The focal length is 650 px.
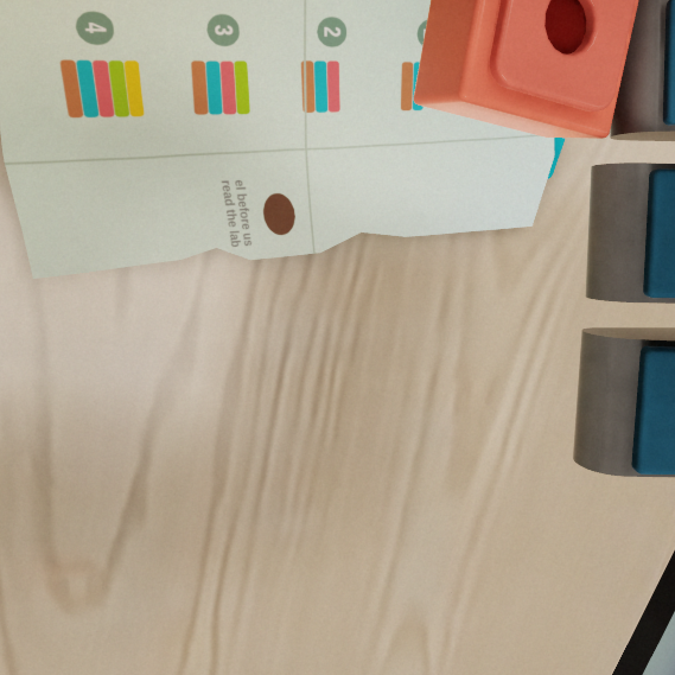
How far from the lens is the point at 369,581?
0.35m

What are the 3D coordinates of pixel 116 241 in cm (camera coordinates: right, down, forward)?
(-7.8, -3.5, 24.1)

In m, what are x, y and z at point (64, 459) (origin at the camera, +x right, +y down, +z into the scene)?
(-0.107, 0.048, 0.281)

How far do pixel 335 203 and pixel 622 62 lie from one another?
15.3cm

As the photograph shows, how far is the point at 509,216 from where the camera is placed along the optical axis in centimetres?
26.8

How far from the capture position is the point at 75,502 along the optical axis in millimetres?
291

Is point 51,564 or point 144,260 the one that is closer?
point 144,260

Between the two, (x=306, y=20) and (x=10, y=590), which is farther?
(x=10, y=590)

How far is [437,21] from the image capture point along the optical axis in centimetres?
10.7

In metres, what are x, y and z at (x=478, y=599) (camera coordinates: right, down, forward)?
(0.084, 0.152, 0.385)

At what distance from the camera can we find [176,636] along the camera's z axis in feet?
1.11

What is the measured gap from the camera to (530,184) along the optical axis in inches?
10.31

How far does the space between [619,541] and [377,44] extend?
0.33 metres

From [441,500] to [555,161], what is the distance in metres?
0.18

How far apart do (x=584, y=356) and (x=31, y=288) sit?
20.4 cm

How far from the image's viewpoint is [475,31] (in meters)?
0.10

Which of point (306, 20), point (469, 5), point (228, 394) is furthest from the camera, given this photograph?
point (228, 394)

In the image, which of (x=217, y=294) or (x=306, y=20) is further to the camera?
(x=217, y=294)

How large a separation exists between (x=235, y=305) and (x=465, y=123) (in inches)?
4.60

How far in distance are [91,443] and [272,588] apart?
12.2 cm

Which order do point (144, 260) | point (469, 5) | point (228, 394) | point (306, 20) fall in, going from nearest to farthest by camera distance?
point (469, 5)
point (306, 20)
point (144, 260)
point (228, 394)

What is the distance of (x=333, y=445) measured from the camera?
31.0cm

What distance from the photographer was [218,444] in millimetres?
295
